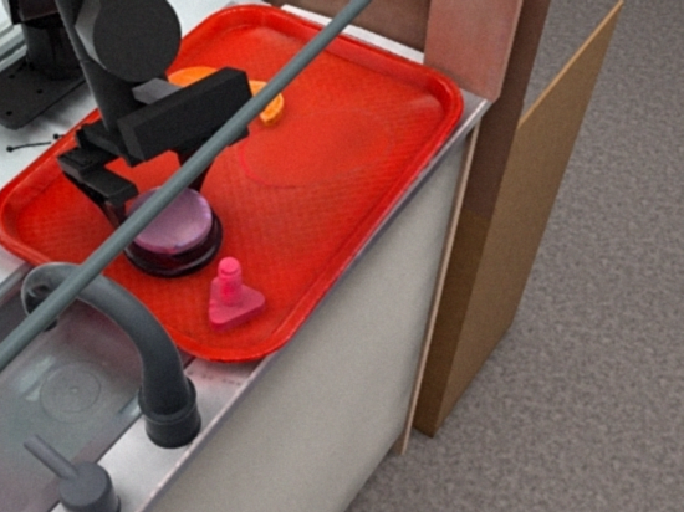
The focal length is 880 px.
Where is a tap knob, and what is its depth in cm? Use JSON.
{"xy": [80, 501], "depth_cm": 57.6}
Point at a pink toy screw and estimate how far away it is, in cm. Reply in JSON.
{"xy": [224, 288], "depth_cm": 68.7}
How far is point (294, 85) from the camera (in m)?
0.89
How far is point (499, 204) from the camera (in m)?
1.05
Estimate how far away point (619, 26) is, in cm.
220.1
